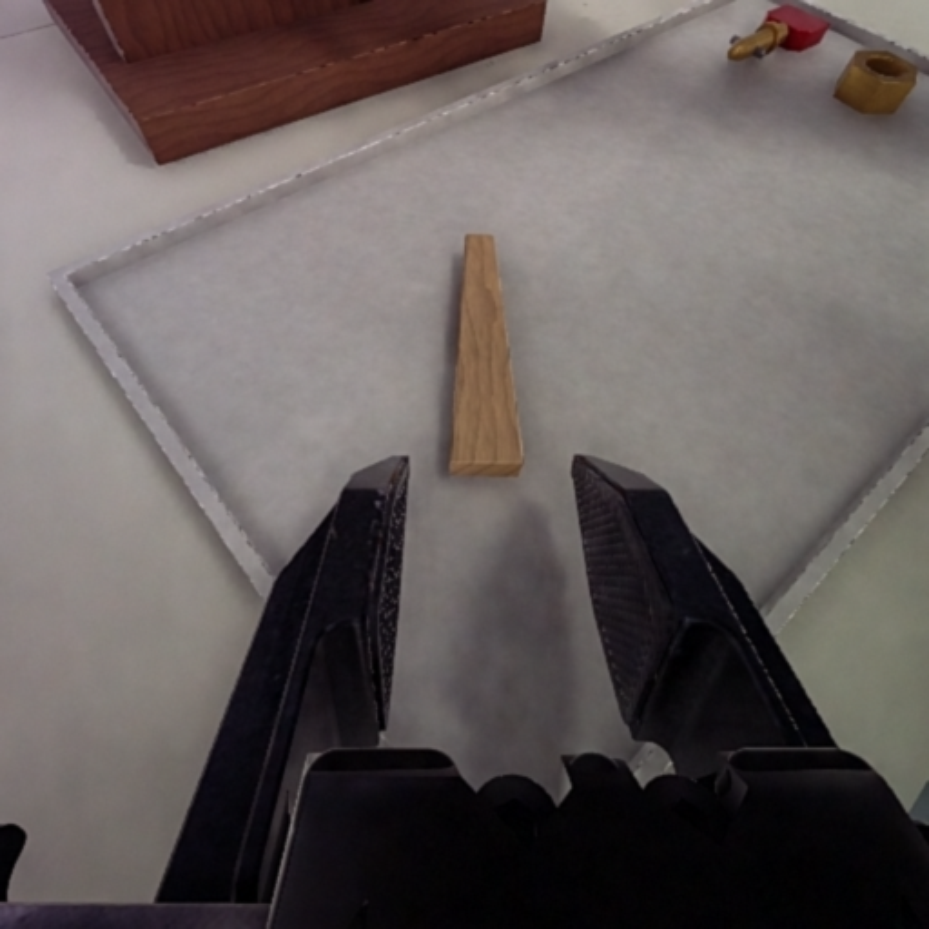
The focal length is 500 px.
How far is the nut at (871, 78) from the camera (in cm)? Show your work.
Actual size ≈ 2.8 cm
Endpoints: (847, 64), (905, 99)
Apparent size = √((905 - 847)² + (99 - 64)²) = 68 px
Distance = focal length · actual size / apparent size = 500 · 2.8 / 68 = 20.6 cm
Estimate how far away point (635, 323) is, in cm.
15.2
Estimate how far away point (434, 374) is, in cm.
13.9
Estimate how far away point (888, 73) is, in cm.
21.6
